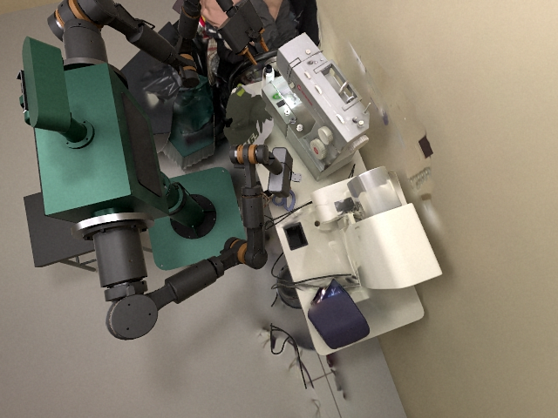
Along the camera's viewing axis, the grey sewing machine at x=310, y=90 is 85.0 centimetres out.
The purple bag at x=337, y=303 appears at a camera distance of 96.2 centimetres.
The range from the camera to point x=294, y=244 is 115.4 centimetres.
